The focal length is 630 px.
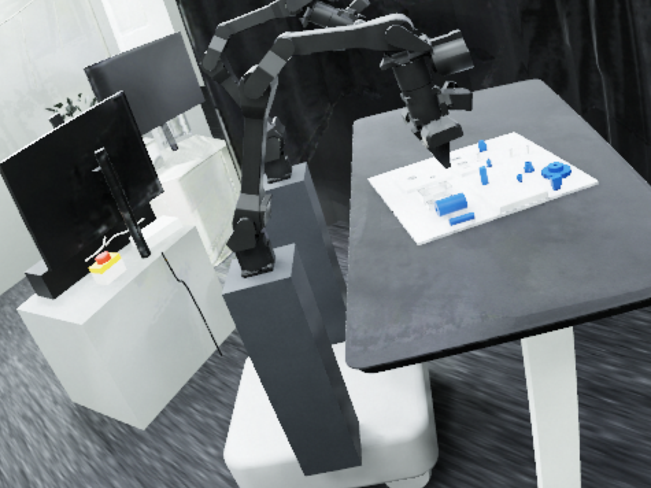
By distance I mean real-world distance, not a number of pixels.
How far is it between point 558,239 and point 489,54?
1650mm

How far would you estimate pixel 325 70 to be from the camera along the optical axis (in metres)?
2.788

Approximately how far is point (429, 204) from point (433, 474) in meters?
0.776

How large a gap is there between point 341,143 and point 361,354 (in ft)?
7.016

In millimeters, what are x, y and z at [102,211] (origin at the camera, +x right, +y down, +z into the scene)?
(-790, -122, 2153)

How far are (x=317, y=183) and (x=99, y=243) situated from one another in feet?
3.744

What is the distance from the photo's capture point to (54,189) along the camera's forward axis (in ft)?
6.548

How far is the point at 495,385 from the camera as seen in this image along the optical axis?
1.817m

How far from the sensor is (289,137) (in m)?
2.950

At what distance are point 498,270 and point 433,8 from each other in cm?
186.1

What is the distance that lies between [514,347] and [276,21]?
68.41 inches

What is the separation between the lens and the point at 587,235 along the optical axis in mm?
1008

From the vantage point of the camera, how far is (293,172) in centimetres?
170.9

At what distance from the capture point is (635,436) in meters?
1.471

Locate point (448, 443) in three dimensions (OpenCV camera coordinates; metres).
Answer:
(0.341, 0.550, 1.670)

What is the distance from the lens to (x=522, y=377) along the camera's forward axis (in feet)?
5.942

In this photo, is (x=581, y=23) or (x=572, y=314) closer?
(x=572, y=314)

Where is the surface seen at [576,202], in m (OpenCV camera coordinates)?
(0.466, -0.083, 1.118)

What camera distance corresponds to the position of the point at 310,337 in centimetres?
124.4
